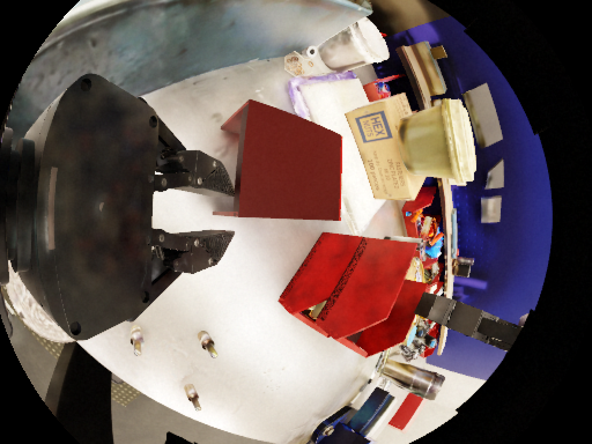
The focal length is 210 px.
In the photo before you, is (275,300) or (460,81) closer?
(275,300)

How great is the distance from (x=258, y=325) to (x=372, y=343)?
0.515ft

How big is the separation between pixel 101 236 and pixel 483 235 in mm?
739

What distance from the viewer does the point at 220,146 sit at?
0.217 m

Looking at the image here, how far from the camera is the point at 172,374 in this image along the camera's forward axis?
0.182 metres

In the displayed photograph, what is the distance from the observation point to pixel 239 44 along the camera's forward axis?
0.165m

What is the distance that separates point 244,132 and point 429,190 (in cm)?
54.1

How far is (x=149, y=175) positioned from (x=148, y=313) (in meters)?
0.183

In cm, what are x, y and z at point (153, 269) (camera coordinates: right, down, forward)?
(-7.8, 2.6, 9.7)

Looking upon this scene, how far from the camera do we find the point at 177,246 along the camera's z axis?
108 millimetres

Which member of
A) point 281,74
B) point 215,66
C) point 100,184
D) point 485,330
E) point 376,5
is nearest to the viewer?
point 100,184

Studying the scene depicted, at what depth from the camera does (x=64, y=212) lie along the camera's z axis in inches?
1.26

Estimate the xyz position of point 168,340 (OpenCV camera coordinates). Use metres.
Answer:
(-0.143, 0.133, 0.184)

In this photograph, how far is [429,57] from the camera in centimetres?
27.3

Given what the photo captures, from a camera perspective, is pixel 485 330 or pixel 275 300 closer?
pixel 485 330

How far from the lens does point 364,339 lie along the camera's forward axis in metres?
0.255

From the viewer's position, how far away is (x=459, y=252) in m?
0.553
